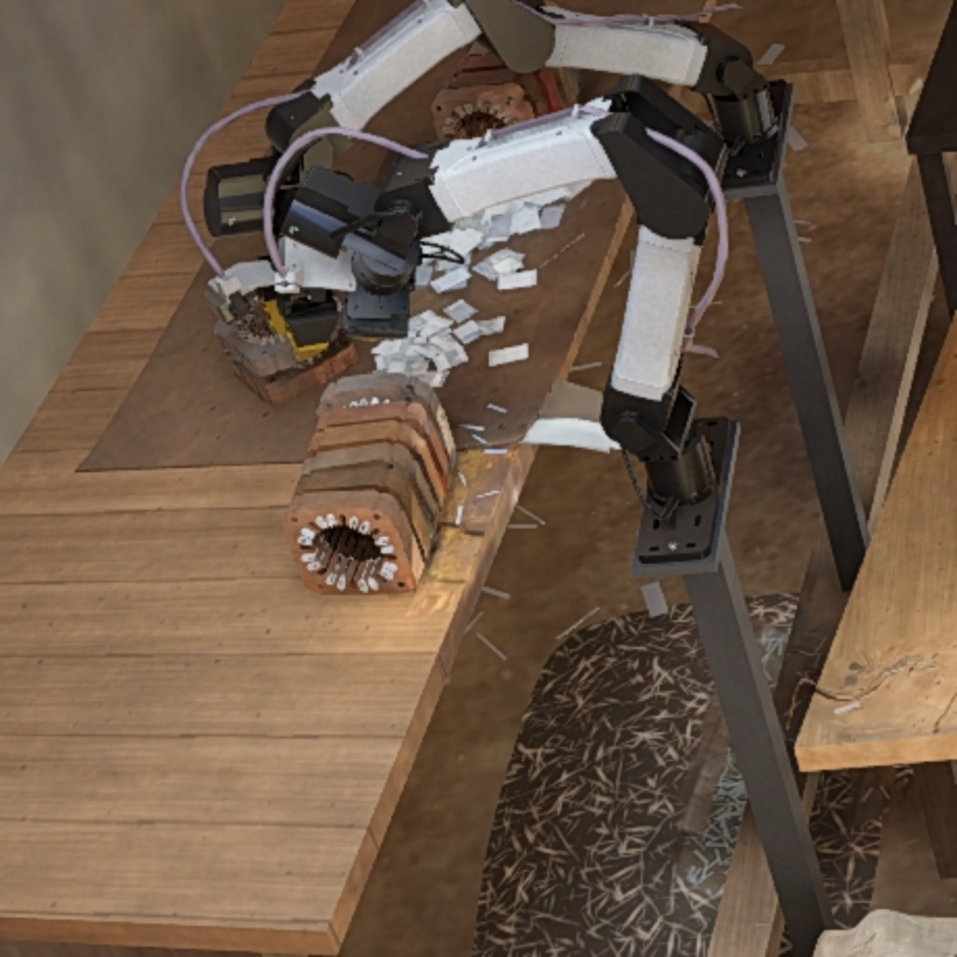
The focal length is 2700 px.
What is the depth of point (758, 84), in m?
2.99
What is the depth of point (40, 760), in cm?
259.3
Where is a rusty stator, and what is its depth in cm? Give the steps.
Position in the image: (396, 546)
Endpoints: (289, 545), (415, 540)
Size in the image = sqrt((415 - 289)^2 + (545 - 540)^2) = 126 px
Physical size ≈ 12.5 cm
Depth = focal length * physical size / size in the image = 2700 * 12.5 / 126 = 267.9 cm
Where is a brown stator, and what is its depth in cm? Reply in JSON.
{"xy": [388, 388], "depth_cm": 269.3}
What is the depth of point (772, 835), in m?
2.85
